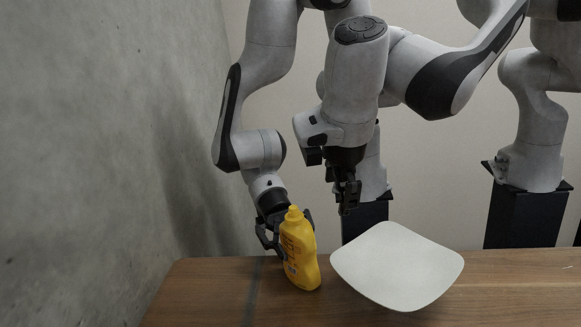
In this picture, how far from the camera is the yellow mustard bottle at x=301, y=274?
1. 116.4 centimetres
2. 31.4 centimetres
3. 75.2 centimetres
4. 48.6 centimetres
3
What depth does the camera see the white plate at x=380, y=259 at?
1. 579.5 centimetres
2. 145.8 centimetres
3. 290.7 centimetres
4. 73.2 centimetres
4
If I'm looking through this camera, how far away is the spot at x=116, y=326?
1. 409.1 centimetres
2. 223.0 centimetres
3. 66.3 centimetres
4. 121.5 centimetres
3
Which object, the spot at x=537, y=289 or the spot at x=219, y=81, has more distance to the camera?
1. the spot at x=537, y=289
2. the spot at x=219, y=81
2
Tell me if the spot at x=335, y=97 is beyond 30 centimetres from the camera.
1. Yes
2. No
1
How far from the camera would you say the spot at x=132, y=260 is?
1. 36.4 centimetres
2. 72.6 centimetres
2
